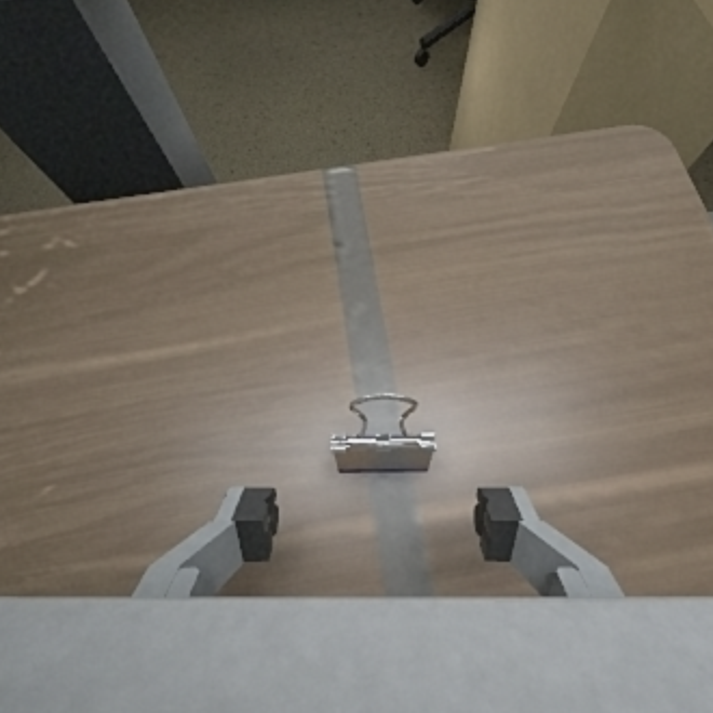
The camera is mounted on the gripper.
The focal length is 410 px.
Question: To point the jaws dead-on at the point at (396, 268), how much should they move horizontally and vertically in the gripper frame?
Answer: Right: 13 millimetres, up: 50 millimetres.

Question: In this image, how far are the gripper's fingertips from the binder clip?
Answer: 49 millimetres.

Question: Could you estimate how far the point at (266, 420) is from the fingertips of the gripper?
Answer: 94 millimetres.

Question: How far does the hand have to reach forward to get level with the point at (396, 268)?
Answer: 137 millimetres.

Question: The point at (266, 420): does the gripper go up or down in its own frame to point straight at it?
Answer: Down.

